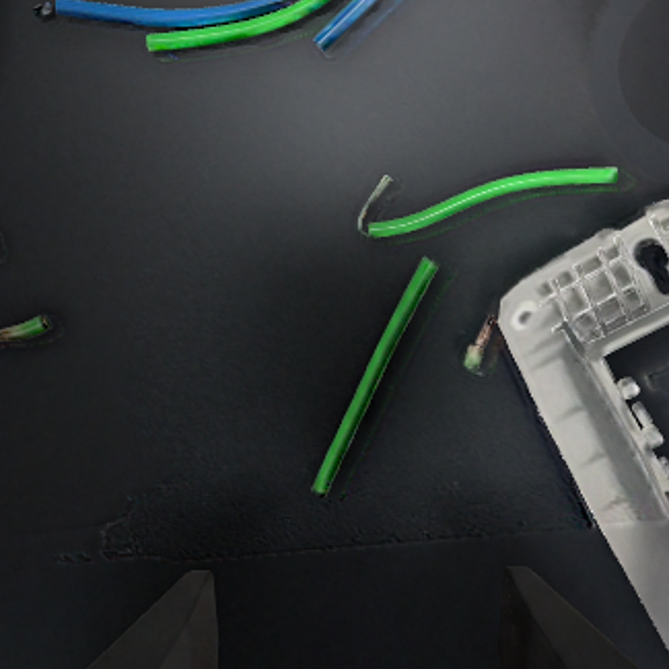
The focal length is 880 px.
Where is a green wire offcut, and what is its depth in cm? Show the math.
Pixel: (406, 311)
Opposite edges: (315, 495), (431, 259)
Size in the image = √((431 − 315)² + (495 − 259)²) = 263 px
Real size ≈ 5.5 cm
Depth = focal length × real size ÷ size in the image = 880 × 5.5 ÷ 263 = 18.4 cm
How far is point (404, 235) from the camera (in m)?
0.183
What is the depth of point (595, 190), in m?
0.182
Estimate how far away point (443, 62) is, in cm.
17.8
